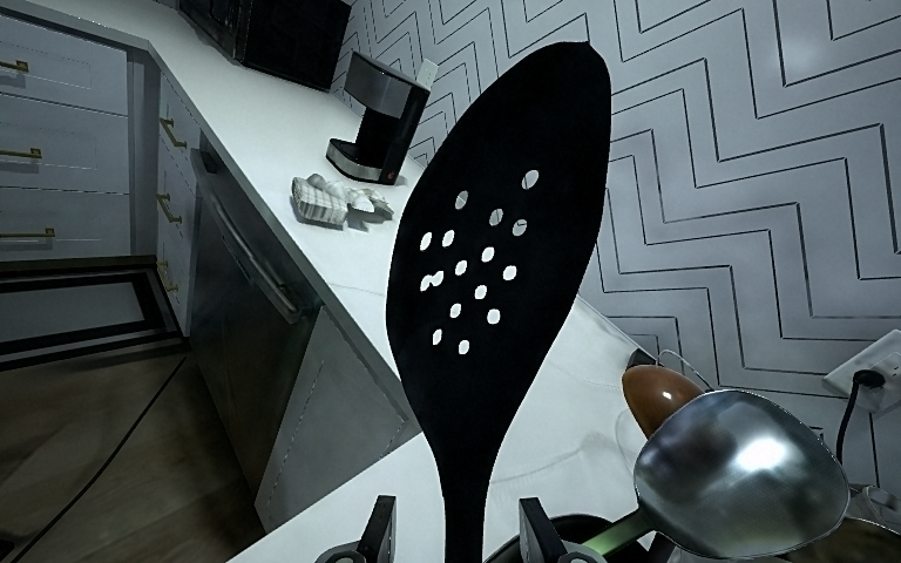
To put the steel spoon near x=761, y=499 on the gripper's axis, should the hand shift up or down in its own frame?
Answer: down
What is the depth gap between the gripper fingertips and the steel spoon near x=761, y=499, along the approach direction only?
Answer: 2.0 inches
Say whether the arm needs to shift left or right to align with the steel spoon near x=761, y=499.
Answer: right
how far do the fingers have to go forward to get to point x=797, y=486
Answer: 1.7 inches
